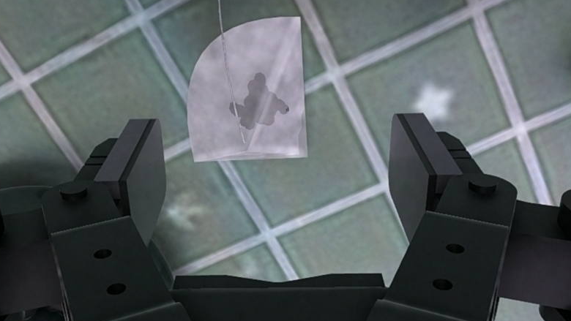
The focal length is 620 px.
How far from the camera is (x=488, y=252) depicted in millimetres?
86

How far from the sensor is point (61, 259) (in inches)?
3.35

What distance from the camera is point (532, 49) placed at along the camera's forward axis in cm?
21.2

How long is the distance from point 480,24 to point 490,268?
143mm

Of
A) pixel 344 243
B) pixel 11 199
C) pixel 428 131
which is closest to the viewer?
pixel 428 131

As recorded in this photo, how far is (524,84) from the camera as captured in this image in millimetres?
217

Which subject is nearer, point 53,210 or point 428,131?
point 53,210

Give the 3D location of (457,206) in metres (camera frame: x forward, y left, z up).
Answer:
(0.108, -0.030, -0.008)

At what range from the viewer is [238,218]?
237 millimetres

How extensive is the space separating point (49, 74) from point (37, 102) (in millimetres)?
12

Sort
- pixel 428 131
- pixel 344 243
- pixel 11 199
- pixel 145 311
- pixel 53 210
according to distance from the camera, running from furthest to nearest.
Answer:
pixel 344 243
pixel 11 199
pixel 428 131
pixel 53 210
pixel 145 311

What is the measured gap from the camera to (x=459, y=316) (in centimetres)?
7.4

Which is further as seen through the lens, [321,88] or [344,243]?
[344,243]

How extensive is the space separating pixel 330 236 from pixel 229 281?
152 millimetres

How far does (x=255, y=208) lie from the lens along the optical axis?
0.772 feet

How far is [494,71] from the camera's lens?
0.215 metres

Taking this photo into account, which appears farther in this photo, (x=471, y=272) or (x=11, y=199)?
(x=11, y=199)

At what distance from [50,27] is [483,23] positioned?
143mm

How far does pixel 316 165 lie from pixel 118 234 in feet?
0.466

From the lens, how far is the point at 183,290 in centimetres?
8.9

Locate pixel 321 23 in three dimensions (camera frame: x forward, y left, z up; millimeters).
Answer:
(206, -12, 45)

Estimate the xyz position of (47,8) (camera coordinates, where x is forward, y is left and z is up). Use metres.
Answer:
(0.201, 0.078, 0.050)
